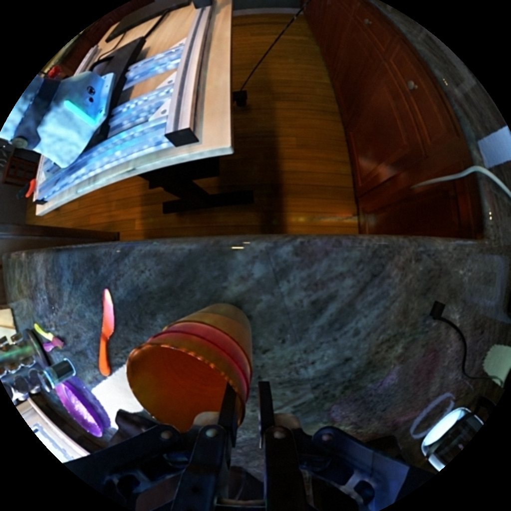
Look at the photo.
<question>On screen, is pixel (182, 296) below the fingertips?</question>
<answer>no</answer>
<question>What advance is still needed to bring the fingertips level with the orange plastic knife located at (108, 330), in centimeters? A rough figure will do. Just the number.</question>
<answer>12</answer>
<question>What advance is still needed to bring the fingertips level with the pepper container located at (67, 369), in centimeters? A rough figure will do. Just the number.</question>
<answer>12</answer>
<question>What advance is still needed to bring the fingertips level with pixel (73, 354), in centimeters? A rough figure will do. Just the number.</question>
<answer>14</answer>
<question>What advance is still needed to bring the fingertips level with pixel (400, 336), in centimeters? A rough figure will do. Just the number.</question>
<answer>9</answer>
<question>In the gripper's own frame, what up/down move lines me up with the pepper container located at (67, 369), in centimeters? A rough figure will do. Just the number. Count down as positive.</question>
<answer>16</answer>
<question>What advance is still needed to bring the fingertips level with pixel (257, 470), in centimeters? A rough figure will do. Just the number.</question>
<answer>11</answer>
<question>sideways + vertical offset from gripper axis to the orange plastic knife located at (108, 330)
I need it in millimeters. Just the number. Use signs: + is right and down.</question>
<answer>[-219, 34]</answer>
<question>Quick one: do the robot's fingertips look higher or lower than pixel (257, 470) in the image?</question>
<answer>higher</answer>
